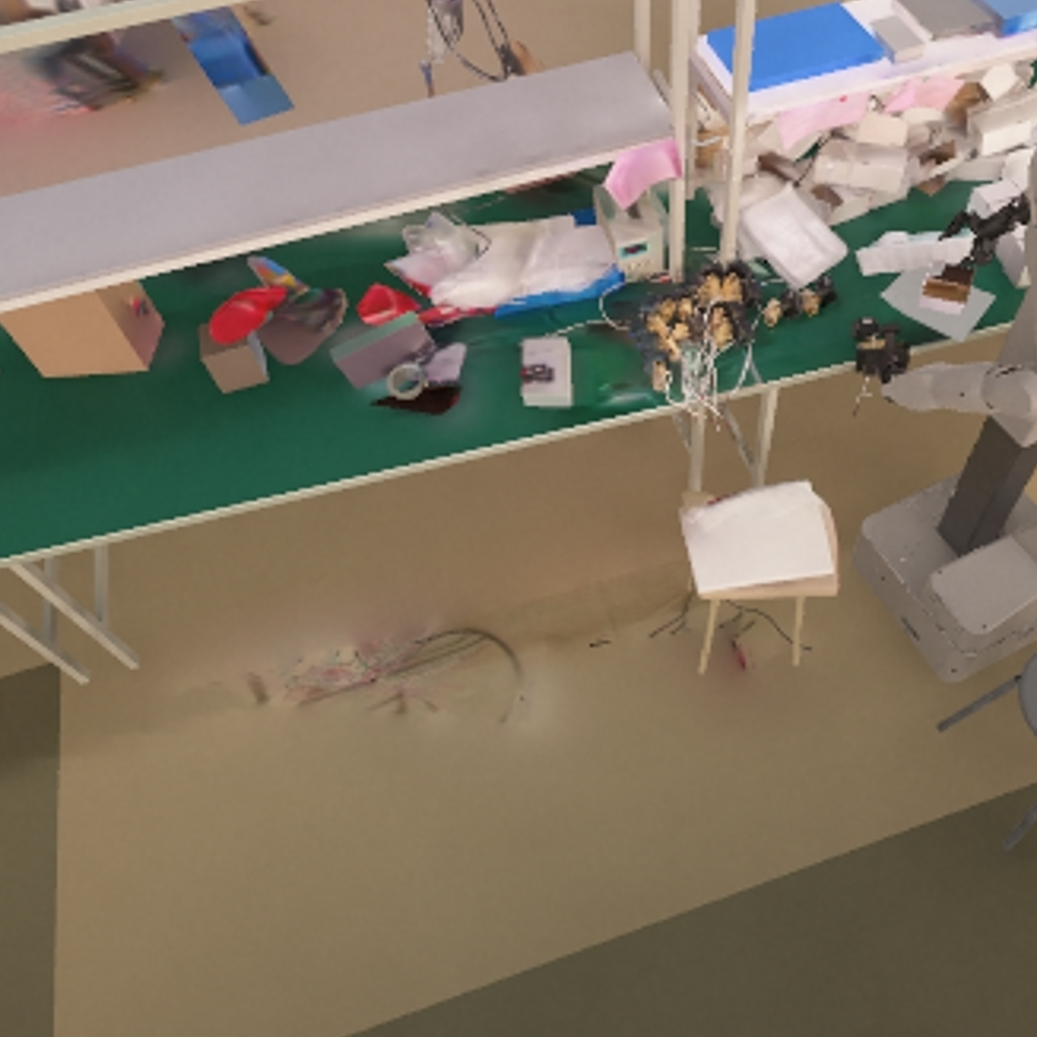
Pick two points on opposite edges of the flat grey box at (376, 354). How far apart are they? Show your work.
Actual size: about 23.5 cm
Endpoints: (343, 371), (426, 330)
Size in the image = sqrt((426 - 343)^2 + (371 - 330)^2) = 93 px
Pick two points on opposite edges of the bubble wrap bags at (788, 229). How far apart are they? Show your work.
Actual size: about 25.3 cm
Endpoints: (762, 200), (824, 269)
Size in the image = sqrt((824 - 762)^2 + (269 - 200)^2) = 93 px
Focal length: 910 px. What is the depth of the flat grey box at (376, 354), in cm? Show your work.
Depth = focal length * actual size / size in the image = 910 * 23.5 / 93 = 229.9 cm
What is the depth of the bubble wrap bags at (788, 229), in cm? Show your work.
Depth = focal length * actual size / size in the image = 910 * 25.3 / 93 = 247.6 cm
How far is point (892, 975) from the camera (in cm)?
223.0
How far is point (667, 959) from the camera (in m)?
2.27
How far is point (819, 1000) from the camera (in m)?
2.21
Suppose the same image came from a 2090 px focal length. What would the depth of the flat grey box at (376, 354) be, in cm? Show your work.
Depth = focal length * actual size / size in the image = 2090 * 23.5 / 93 = 528.1 cm
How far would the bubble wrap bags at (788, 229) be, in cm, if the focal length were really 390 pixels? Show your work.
Depth = focal length * actual size / size in the image = 390 * 25.3 / 93 = 106.1 cm
